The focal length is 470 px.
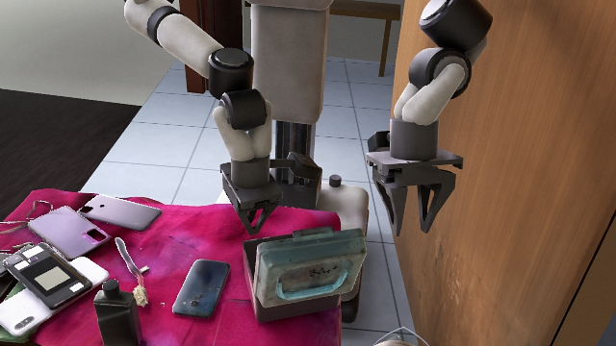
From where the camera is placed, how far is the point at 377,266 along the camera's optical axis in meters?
1.514

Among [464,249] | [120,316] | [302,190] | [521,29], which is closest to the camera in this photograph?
[120,316]

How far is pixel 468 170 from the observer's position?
88.0 cm

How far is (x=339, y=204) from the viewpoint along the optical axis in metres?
1.464

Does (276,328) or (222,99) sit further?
(276,328)

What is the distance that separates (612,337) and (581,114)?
1.084 metres

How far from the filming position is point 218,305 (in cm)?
76.4

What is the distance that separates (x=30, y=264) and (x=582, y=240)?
813 mm

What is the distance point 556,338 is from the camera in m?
0.582

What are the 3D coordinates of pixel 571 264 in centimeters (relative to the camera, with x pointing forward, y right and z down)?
(55.0, 30.7, 10.7)

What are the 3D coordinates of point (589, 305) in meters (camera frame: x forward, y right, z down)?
(0.547, 0.327, 0.154)

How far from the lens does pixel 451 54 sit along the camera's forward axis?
0.525m

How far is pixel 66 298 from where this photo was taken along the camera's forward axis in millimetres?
731

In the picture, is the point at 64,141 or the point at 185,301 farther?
the point at 64,141

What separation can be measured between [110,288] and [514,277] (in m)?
0.565

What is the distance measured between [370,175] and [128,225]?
1240 millimetres

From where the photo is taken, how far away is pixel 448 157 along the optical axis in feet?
1.840
